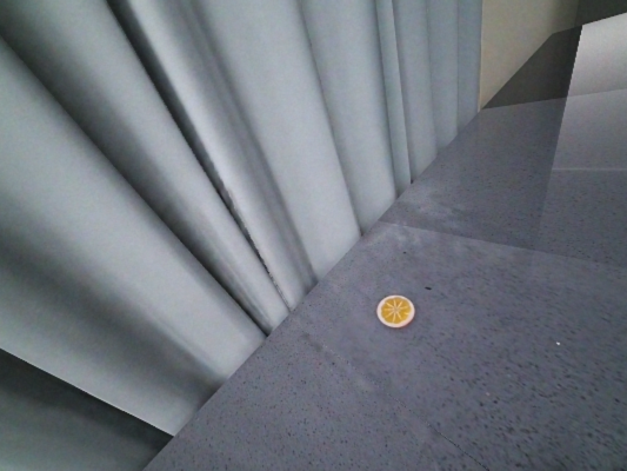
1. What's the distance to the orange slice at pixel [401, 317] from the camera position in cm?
34.7 centimetres.
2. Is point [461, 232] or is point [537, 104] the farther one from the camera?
Point [537, 104].
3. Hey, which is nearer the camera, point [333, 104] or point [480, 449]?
Point [480, 449].
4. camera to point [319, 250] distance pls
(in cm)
54.4 centimetres.
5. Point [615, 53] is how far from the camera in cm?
81.9 centimetres.
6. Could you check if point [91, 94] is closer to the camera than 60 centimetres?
Yes.
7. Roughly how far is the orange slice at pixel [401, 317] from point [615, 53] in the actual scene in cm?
131.0 centimetres.
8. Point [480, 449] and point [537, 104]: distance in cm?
96.9 centimetres.
